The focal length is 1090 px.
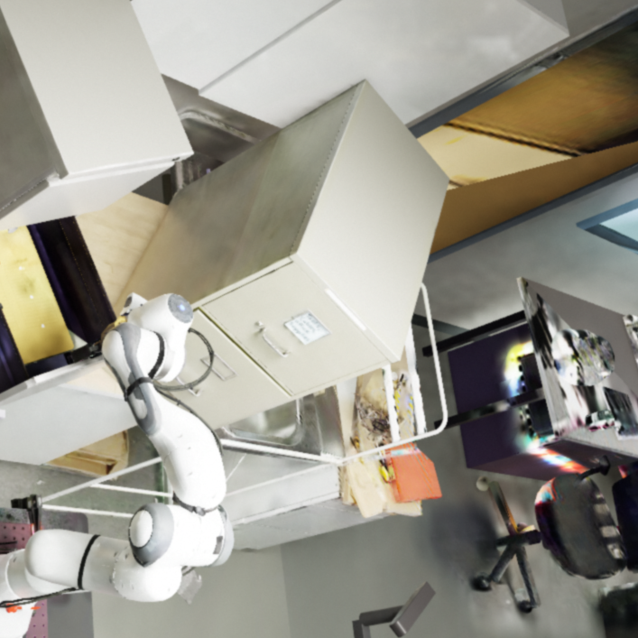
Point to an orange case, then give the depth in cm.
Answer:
[424, 483], 377.5 cm

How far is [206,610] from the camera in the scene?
4053 millimetres

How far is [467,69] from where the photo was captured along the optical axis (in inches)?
114.49

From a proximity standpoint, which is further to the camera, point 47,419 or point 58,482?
point 58,482

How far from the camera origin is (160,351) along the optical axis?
220.2 cm

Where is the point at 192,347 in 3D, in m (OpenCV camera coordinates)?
(-0.318, 0.072, 2.712)

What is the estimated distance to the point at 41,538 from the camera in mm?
2177

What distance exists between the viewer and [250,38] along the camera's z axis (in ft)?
8.69

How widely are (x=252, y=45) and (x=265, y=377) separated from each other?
82.4 centimetres

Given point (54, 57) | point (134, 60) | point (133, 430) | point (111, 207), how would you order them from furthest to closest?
point (133, 430) > point (111, 207) > point (134, 60) > point (54, 57)

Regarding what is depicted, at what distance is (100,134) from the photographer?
7.190ft

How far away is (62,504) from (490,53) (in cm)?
207.3

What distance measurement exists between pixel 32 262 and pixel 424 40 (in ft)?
3.68

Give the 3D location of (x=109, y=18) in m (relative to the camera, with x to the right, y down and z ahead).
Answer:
(-0.453, -0.651, 2.327)

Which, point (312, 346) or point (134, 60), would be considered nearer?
point (134, 60)

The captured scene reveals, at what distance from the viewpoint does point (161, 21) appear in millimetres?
2535

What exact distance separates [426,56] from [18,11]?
3.650 ft

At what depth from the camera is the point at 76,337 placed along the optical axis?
8.641 ft
